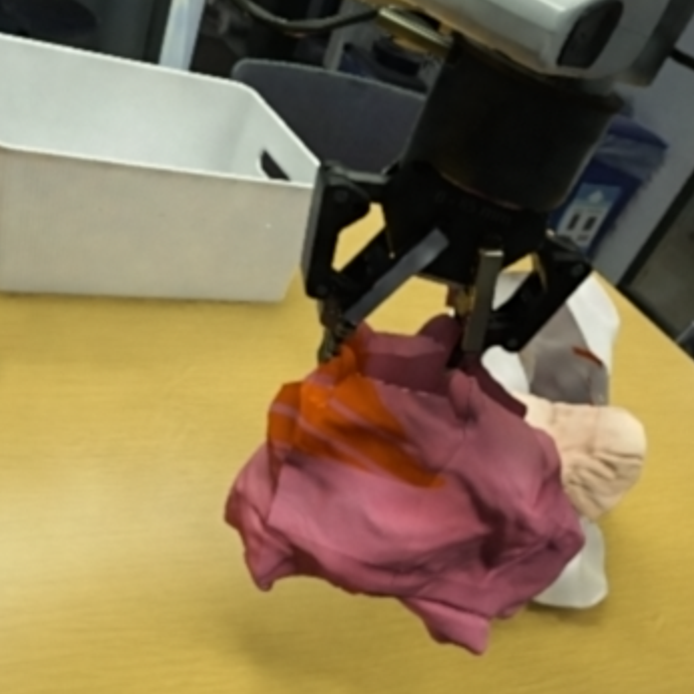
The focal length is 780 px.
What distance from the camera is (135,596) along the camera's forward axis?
0.551 meters

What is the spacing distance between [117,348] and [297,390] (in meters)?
0.423

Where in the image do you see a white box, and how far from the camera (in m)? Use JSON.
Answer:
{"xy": [173, 195], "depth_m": 0.807}

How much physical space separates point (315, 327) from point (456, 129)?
641mm

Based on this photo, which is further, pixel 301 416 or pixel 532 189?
pixel 301 416

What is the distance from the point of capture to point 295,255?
0.938 m

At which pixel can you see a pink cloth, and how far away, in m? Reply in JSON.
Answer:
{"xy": [466, 492], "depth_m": 0.411}

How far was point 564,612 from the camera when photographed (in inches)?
28.01

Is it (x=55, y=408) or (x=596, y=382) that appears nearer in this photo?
(x=55, y=408)

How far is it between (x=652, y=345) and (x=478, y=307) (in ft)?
3.348

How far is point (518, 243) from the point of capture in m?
0.383

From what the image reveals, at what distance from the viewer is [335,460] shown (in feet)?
1.363

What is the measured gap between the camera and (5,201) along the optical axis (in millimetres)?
728

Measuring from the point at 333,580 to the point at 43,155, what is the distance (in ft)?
1.651

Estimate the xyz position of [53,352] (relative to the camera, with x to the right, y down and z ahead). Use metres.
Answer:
(-0.287, 0.007, 0.746)

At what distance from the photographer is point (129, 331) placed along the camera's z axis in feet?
2.687

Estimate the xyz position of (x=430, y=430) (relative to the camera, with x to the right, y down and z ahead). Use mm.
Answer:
(42, 44, 398)

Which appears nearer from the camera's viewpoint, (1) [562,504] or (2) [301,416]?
(2) [301,416]

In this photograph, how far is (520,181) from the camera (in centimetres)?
33.6
